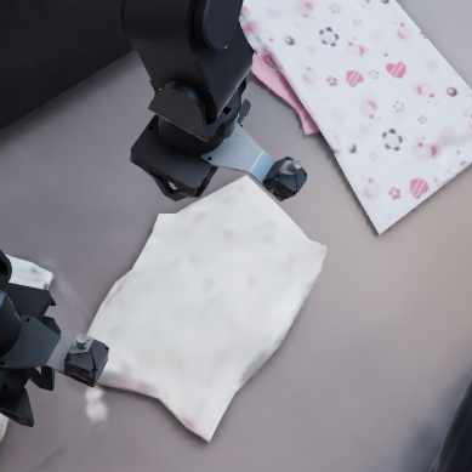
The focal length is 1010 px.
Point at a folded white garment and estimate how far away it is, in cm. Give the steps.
Position in the image: (189, 300)
Opposite edges: (138, 258), (277, 347)
Apparent size = √((277 − 138)² + (347 − 258)²) = 165 px
True size ≈ 16.0 cm
Distance = focal length × true size ÷ apparent size = 1010 × 16.0 ÷ 165 = 97.9 cm
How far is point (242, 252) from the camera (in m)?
0.984
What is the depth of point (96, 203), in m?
1.022
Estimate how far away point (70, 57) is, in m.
1.004
